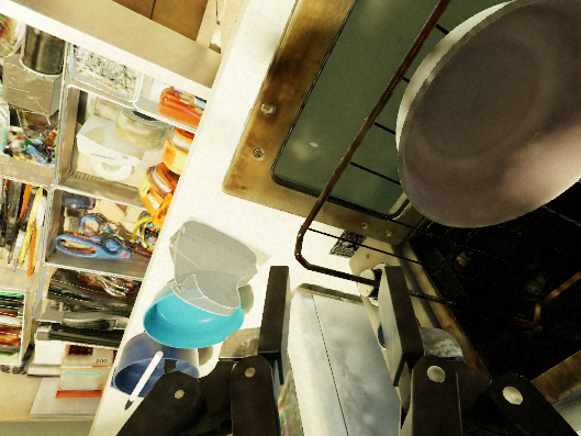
(1) Which of these is closer to the viewer: the pink bowl @ (505, 132) or the spot at (30, 233)? Use a full sentence.
Solution: Between the pink bowl @ (505, 132) and the spot at (30, 233), the lens is nearest to the pink bowl @ (505, 132).
(2) Please give distance of the spot at (267, 48) from the pink bowl @ (505, 132). Roughly is fine. Use a full sentence.
Solution: The actual distance between the spot at (267, 48) and the pink bowl @ (505, 132) is close to 0.19 m.
(3) i need the depth for the spot at (469, 291)
Roughly is fine. Use a full sentence.
Solution: The distance between the lens and the spot at (469, 291) is 0.32 m.
(4) depth check: the spot at (267, 48) vs the spot at (526, 302), which is farther
Use a full sentence.
Solution: In terms of distance to the camera, between the spot at (267, 48) and the spot at (526, 302) the larger belongs to the spot at (526, 302).
(5) depth of the spot at (252, 372)
Roughly is fine. Use a full sentence.
Solution: The camera sees the spot at (252, 372) at a depth of 0.09 m.
(6) Under 0.4 m from the camera, the spot at (481, 197)?
Solution: Yes.
(7) Need depth of the spot at (333, 47) from the camera. Roughly is fine. Use a full sentence.
Solution: The depth of the spot at (333, 47) is 0.24 m.
